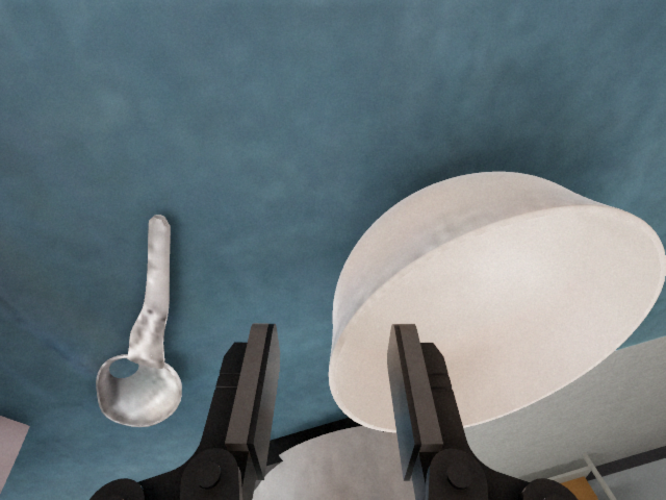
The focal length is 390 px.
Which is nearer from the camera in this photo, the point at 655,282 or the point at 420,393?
the point at 420,393

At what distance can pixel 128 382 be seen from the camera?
0.699 ft

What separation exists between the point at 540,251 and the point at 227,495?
0.158m

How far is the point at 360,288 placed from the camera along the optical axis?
0.119 metres

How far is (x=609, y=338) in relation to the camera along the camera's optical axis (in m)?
0.160

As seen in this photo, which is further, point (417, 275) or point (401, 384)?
point (417, 275)

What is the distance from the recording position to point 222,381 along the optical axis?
0.347 feet

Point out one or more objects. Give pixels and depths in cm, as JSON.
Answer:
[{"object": "silver spoon", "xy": [160, 393], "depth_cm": 21.5}]

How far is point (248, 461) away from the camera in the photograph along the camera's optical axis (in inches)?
3.59

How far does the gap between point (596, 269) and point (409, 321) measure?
8.4 cm

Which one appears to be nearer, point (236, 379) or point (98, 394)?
point (236, 379)

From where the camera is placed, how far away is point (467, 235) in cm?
10.1

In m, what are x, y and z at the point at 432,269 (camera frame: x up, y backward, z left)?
(-0.010, -0.193, -0.049)

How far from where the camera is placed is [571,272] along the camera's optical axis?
0.554ft

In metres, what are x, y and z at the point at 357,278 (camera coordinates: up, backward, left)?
(-0.009, -0.126, -0.008)

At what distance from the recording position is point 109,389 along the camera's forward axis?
21.1 cm
